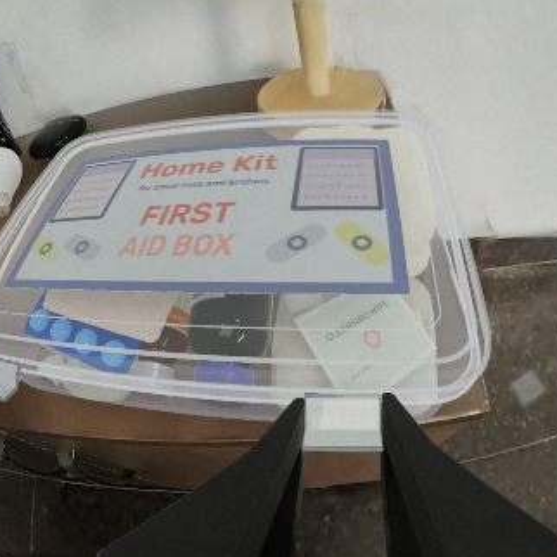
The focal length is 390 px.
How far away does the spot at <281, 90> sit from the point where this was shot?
28.5 cm
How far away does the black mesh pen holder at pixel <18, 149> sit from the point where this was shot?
33.7 cm
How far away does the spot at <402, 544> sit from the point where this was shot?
7.4 cm
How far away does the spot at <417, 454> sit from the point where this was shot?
6.5 cm
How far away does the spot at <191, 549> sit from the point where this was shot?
4.4 cm
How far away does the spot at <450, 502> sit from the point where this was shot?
4.8 cm
